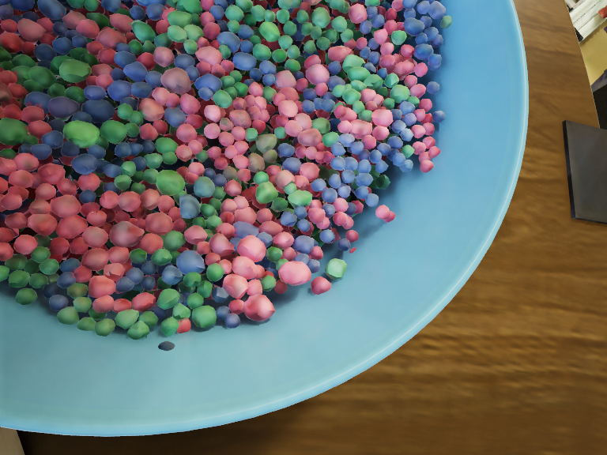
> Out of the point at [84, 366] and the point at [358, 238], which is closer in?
the point at [84, 366]
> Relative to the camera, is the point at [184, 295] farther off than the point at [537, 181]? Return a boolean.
false
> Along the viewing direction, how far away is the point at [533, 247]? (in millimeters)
approximately 181 mm
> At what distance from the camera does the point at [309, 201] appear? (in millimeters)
approximately 113 mm
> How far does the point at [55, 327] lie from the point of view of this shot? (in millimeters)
approximately 87 mm
